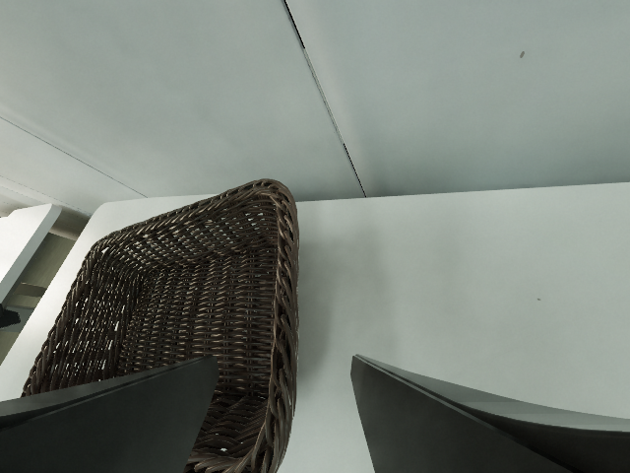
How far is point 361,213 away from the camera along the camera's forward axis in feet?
0.727

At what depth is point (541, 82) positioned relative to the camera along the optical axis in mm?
145

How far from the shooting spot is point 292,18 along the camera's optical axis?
0.136 m

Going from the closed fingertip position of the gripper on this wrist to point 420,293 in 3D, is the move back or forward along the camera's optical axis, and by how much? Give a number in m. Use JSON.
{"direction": "forward", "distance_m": 0.081}

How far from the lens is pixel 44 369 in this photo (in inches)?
8.43

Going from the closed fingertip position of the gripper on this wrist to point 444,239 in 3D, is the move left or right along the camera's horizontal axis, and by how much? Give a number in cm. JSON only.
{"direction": "right", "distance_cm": 10.9}

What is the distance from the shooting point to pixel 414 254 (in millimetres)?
187

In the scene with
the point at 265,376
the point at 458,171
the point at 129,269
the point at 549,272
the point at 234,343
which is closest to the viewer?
the point at 549,272

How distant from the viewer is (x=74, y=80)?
7.22 inches

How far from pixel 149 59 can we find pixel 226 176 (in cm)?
13.3

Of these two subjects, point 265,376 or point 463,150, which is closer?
point 265,376

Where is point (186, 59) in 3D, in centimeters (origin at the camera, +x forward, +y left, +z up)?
(15.9, 9.3, 12.5)

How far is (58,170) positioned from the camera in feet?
1.305

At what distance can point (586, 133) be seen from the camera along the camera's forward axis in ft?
0.554

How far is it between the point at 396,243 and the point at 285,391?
13.5 cm

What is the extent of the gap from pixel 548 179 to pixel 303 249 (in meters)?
0.218

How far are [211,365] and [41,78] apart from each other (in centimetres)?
29.5

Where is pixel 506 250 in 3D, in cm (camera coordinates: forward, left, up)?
(16.5, -12.7, -1.0)

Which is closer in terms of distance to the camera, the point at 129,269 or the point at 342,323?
the point at 342,323

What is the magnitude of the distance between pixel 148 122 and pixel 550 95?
314 mm

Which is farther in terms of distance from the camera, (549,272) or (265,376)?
(265,376)

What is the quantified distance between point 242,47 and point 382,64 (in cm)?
9.1

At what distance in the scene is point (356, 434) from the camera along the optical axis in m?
0.153

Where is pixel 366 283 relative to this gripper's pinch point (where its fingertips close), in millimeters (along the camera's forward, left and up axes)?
(99, -53, 13)

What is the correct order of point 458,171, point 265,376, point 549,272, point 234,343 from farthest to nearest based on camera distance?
point 458,171, point 234,343, point 265,376, point 549,272

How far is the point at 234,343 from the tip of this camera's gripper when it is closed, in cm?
12.7

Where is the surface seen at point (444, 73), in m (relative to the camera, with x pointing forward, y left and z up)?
(0.147, -0.077, 0.099)
